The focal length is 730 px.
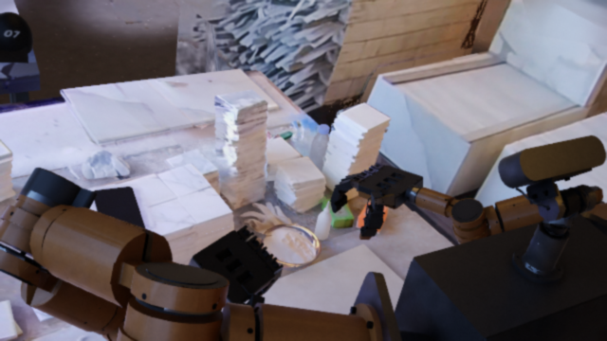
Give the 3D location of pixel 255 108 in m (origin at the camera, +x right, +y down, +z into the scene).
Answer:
(-0.121, -0.157, 1.850)

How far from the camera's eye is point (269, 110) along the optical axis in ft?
7.813

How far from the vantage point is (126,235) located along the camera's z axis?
95.7 cm

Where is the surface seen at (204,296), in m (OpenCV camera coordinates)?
(-0.120, 0.154, 0.888)

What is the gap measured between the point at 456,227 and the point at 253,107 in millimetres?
581

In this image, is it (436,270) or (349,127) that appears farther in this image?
(349,127)

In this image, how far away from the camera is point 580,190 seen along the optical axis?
97.5 centimetres

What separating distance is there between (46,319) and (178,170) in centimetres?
45.3

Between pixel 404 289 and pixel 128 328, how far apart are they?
39.0cm

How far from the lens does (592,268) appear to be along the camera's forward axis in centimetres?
106.3

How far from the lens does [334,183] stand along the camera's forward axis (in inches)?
81.57

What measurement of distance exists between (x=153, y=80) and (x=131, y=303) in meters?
1.577

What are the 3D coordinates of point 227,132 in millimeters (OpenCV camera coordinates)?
(-194, -98, 1863)

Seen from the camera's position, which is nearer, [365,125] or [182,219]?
[182,219]

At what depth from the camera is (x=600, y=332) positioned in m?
1.090

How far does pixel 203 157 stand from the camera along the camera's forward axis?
1.924 meters

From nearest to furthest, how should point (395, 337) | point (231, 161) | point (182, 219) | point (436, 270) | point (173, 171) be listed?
point (395, 337)
point (436, 270)
point (182, 219)
point (173, 171)
point (231, 161)

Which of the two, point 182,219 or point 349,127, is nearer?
point 182,219

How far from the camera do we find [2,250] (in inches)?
41.18

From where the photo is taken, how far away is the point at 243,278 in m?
1.428

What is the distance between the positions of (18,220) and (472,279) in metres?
0.650

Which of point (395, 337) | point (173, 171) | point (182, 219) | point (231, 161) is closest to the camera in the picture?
point (395, 337)

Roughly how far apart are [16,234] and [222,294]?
34.7 centimetres
